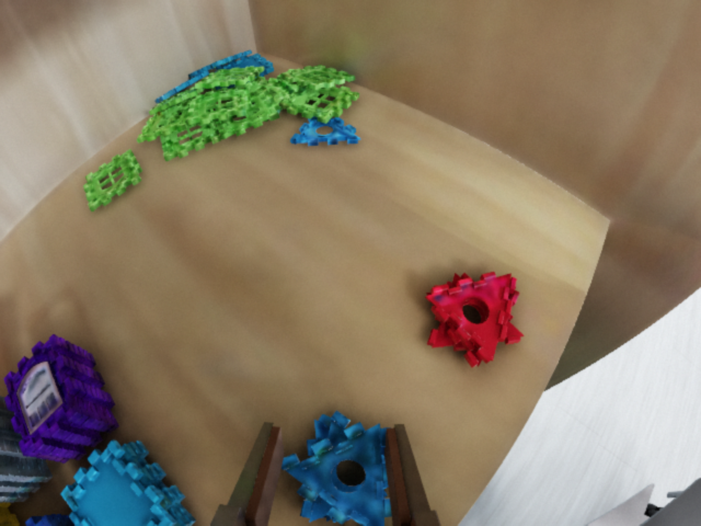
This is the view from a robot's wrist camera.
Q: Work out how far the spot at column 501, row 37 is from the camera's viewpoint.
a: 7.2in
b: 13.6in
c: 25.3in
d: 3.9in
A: a: 7.2in
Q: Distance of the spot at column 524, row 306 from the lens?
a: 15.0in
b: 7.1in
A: b: 7.1in
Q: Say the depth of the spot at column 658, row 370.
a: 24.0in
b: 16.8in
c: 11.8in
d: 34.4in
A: d: 34.4in
